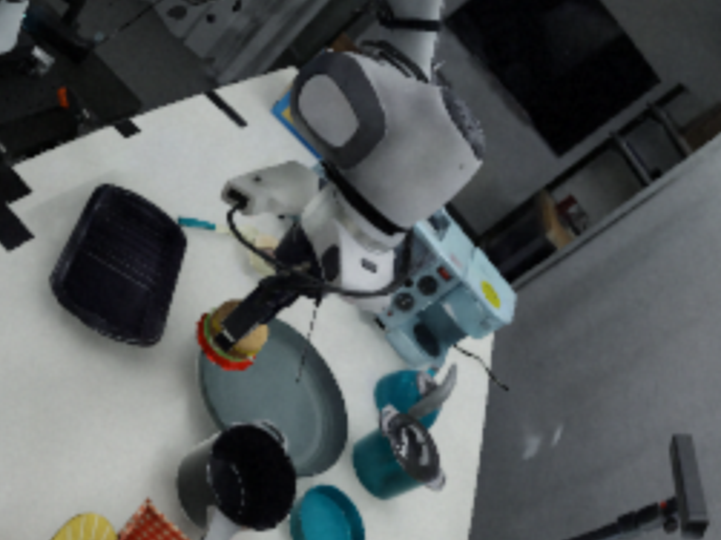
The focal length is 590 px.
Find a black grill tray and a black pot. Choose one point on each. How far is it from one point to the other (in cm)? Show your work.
Black grill tray: pixel (104, 259), depth ≈ 71.8 cm
Black pot: pixel (242, 475), depth ≈ 68.0 cm
Gap in the image plane ≈ 32.1 cm
Depth gap = 71.8 - 68.0 = 3.8 cm
Straight-line distance = √(gap in the image plane² + depth gap²) = √(32.1² + 3.8²) = 32.3 cm
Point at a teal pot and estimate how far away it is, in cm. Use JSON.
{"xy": [371, 466], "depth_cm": 82.1}
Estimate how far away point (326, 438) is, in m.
0.827
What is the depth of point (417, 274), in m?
1.016
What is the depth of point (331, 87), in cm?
47.4
